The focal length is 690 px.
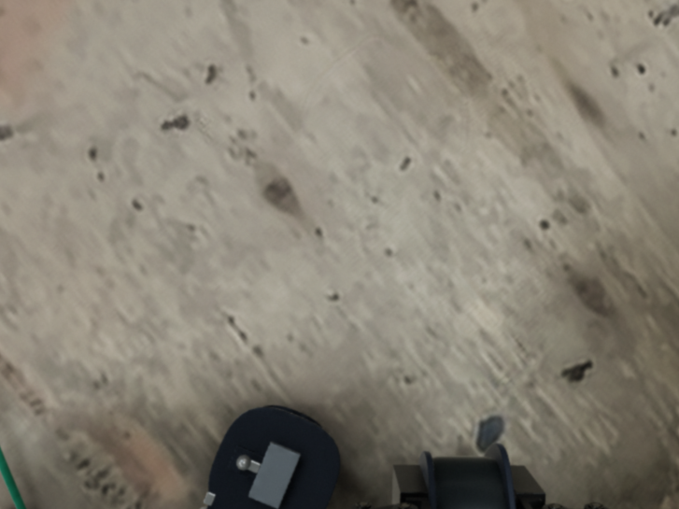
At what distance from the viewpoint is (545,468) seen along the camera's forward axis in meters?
0.219

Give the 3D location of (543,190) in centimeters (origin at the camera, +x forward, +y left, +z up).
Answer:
(22.6, -6.7, 2.1)

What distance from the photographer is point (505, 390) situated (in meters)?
0.221

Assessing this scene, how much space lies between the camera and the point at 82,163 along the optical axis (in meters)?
0.223

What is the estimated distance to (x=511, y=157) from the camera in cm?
22.6

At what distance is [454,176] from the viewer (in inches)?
8.87

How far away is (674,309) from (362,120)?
0.389 feet

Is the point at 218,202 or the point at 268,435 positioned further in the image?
the point at 218,202

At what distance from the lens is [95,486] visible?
0.215 metres

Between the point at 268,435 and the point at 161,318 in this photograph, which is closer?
the point at 268,435

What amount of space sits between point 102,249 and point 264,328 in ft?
0.190

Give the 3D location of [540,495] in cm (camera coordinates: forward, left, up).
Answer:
(18.1, -5.3, -6.4)

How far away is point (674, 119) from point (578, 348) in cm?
8.3

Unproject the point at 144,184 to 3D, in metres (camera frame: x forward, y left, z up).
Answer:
(0.223, 0.063, 0.023)

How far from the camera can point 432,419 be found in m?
0.220

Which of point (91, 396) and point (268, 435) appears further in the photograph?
point (91, 396)

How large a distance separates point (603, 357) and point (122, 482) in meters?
0.158

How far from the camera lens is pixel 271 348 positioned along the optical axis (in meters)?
0.220

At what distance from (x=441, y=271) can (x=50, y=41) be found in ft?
0.484

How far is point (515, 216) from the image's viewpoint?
225 mm

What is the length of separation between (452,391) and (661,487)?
7.3cm
